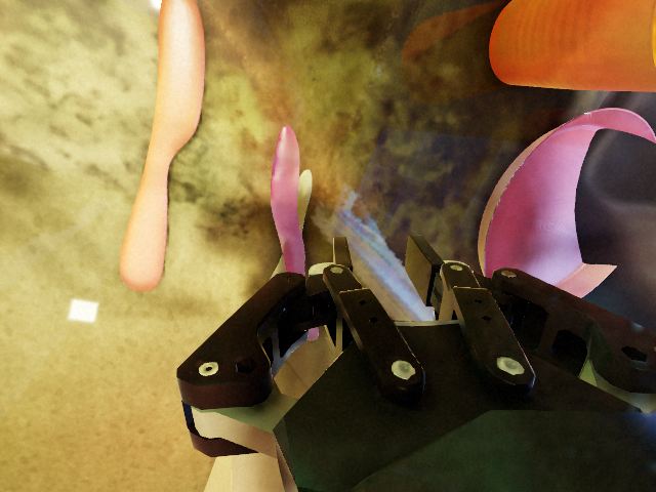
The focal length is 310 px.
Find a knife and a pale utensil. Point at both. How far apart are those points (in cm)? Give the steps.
Knife: at (287, 169), depth: about 20.1 cm
Pale utensil: at (302, 207), depth: about 21.6 cm
Offset in the image plane: about 2.4 cm
Depth offset = 21.6 - 20.1 = 1.5 cm
Total distance = sqrt(offset in the image plane^2 + depth offset^2) = sqrt(2.4^2 + 1.5^2) = 2.8 cm
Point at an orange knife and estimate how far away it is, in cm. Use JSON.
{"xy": [185, 52], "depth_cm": 16.3}
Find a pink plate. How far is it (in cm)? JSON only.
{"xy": [538, 180], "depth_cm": 26.9}
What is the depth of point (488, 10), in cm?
20.5
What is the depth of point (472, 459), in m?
0.038
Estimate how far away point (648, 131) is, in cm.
25.9
